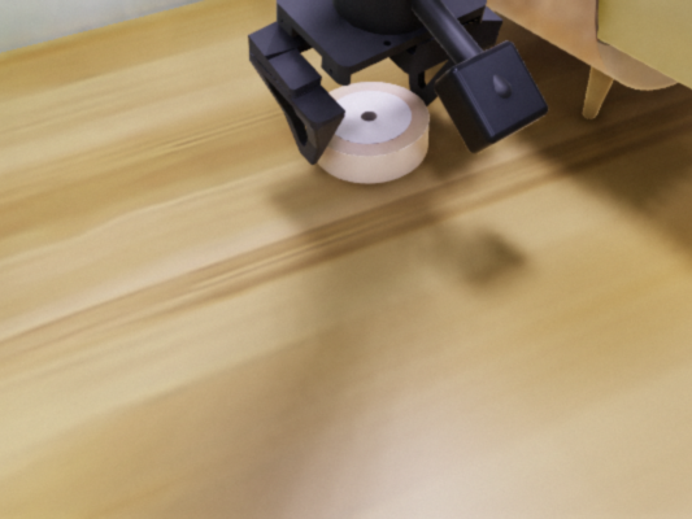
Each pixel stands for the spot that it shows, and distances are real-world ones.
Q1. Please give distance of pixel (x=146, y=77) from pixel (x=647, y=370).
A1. about 411 mm

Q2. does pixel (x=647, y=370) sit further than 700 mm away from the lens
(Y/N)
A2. N

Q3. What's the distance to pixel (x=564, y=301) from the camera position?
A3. about 397 mm

